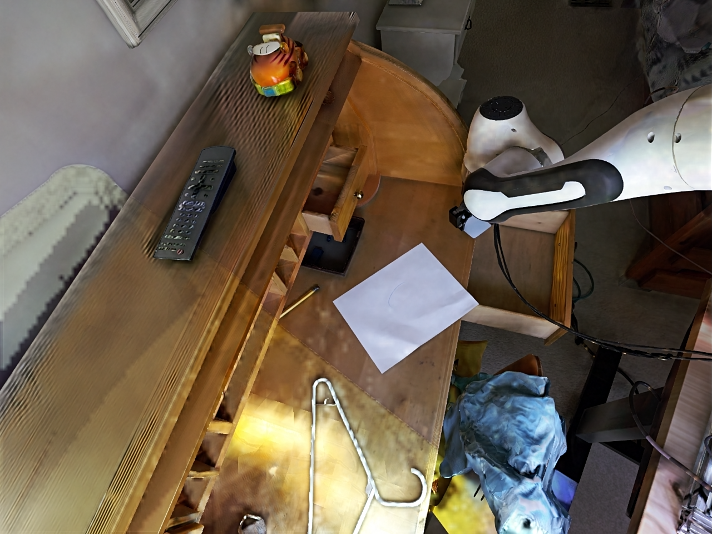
Depth reading at the white clothes hanger near column 371, row 489? Answer in m.
0.703 metres.

Depth reading at the dark grey remote control near column 193, row 211? Answer in m.
0.517 metres.

Depth reading at point column 443, row 238? Answer in m.
0.939 metres.

Depth reading at the orange toy car near column 281, row 60? Answer in m.
0.600 metres.

Depth reading at the blue cloth near column 485, row 435? Answer in m.
0.730 metres.

Depth reading at point column 474, row 300? Answer in m.
0.848 metres.

